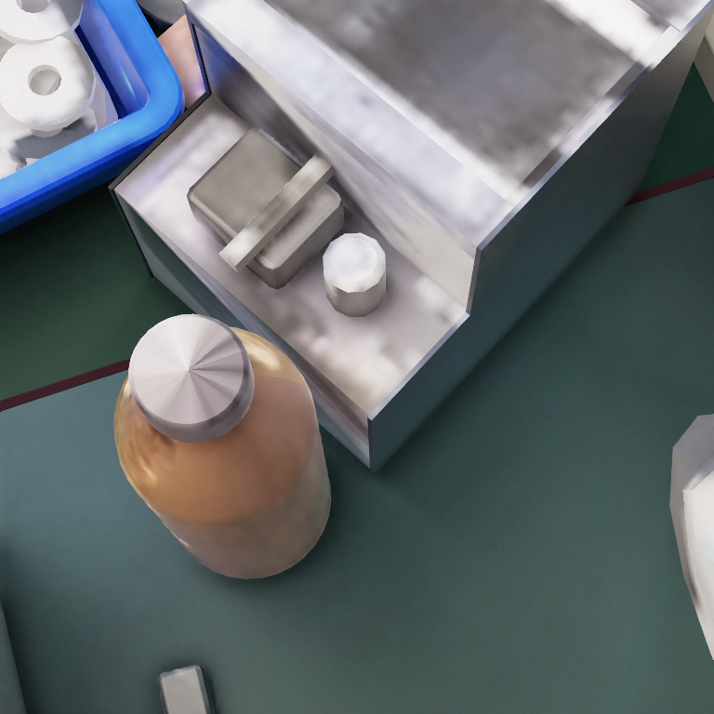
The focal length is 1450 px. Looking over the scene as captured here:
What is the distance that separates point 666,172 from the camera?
64.0cm

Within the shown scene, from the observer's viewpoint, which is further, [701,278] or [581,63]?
[701,278]

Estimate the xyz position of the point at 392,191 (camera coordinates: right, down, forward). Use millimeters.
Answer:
(12, -54, 475)

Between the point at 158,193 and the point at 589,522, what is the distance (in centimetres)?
22.1

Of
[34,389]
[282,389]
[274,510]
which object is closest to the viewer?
[282,389]

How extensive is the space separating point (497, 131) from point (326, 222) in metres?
0.074

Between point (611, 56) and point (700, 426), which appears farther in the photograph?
point (700, 426)

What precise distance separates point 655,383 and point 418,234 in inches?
6.58

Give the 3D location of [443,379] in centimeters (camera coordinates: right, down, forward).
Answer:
(3.4, 0.9, 57.4)

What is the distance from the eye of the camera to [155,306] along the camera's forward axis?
627mm

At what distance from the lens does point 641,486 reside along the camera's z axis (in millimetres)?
601

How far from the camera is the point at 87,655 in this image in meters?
0.586

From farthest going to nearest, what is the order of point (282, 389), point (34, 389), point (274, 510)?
1. point (34, 389)
2. point (274, 510)
3. point (282, 389)

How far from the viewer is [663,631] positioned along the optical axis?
1.918ft

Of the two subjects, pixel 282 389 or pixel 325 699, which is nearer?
pixel 282 389

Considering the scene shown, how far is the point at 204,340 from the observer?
1.340ft

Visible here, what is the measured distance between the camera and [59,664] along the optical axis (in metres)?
0.586

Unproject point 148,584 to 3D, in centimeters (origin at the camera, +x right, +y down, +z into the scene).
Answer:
(-8.5, 9.3, 59.4)

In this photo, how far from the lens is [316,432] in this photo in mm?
471

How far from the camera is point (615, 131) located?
1.631ft

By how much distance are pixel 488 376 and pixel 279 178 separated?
14.9cm

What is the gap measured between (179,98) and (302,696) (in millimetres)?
245

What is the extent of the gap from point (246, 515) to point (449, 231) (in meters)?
0.111
